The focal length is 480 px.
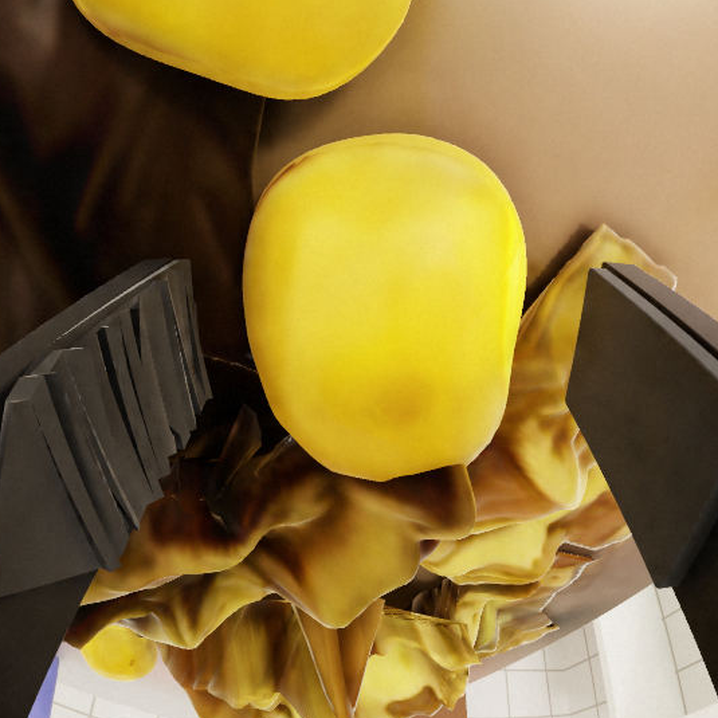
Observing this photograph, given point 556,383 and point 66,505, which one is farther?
point 556,383

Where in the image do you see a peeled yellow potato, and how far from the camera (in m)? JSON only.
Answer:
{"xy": [401, 289], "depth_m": 0.068}

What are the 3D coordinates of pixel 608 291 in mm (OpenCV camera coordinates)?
(38, -11, 66)

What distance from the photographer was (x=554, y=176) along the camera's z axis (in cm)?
9.2

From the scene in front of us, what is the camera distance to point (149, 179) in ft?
0.263

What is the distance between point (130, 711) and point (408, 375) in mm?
1943

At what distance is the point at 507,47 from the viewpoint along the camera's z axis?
76mm

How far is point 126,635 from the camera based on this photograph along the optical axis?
0.244 m

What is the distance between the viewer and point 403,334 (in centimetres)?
7.1

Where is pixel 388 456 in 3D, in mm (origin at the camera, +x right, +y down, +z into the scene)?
(5, 18, 86)

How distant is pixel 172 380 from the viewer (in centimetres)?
7.3

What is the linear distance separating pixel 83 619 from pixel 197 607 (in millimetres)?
35

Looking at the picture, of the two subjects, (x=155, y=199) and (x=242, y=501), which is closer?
(x=155, y=199)

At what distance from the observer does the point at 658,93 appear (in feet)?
0.251

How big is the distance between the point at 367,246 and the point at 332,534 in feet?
0.239

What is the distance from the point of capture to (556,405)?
10.5 cm

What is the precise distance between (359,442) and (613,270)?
0.173 feet

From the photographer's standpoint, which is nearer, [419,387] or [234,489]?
[419,387]
